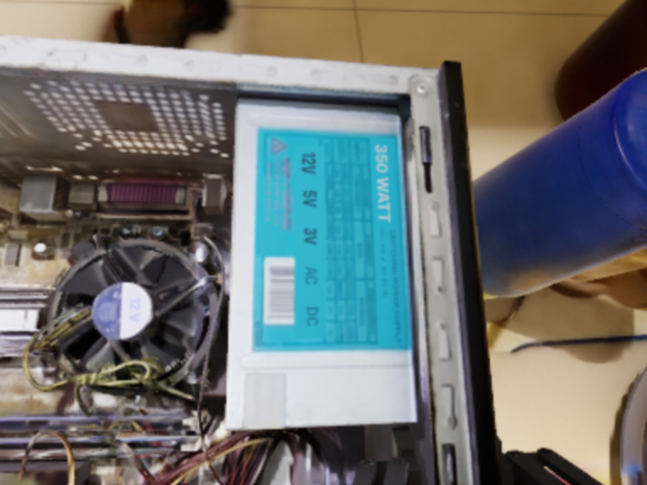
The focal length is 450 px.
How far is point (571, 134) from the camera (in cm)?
19.9
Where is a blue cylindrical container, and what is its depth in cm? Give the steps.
Pixel: (531, 203)
Endpoints: (512, 155), (586, 271)
Apparent span = sqrt((586 - 512)^2 + (271 - 155)^2) = 138 px
True span ≈ 7.2 cm
Depth = focal length * true span / apparent span = 450 * 7.2 / 138 = 23.5 cm
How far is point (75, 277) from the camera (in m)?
0.268
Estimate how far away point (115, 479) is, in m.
0.279
